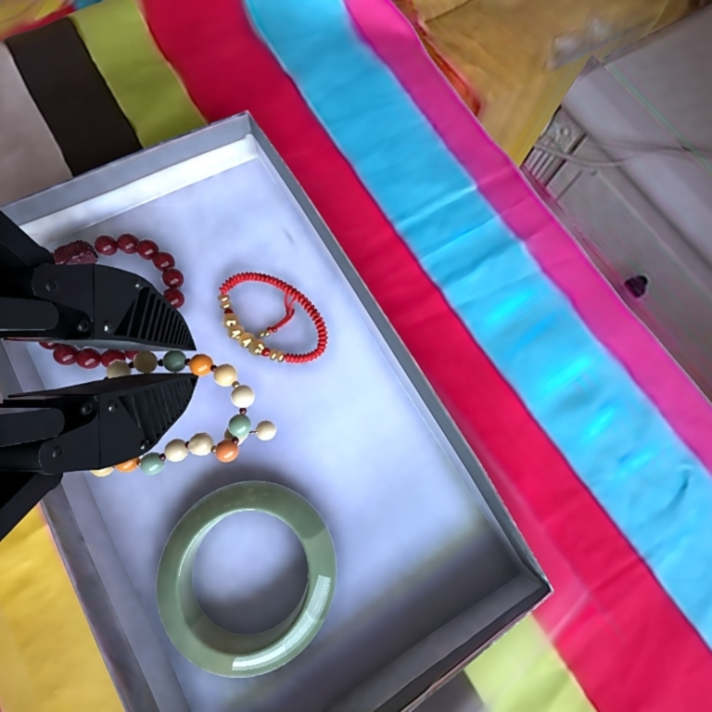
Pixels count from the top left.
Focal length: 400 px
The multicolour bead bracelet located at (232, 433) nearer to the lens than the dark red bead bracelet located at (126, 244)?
yes
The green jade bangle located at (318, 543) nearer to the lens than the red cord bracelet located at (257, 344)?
yes
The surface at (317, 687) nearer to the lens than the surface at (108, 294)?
no
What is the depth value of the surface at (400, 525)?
roughly 21cm
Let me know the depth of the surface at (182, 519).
roughly 19cm
